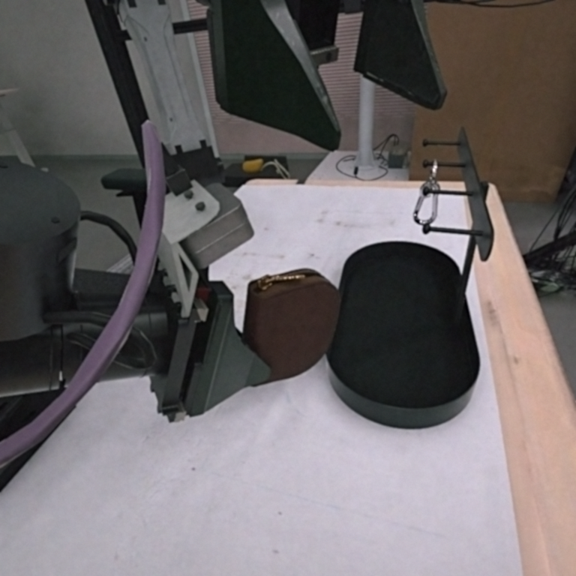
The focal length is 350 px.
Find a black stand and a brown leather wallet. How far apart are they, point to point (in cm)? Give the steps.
Black stand: at (408, 310), depth ≈ 45.0 cm
Brown leather wallet: at (284, 338), depth ≈ 29.7 cm
Difference in the image plane ≈ 15.7 cm
Depth difference = 45.0 − 29.7 = 15.3 cm
Straight-line distance = √(difference in the image plane² + depth difference²) = √(15.7² + 15.3²) = 21.9 cm
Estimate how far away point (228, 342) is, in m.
0.239
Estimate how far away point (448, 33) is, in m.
1.661
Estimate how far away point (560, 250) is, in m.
1.345
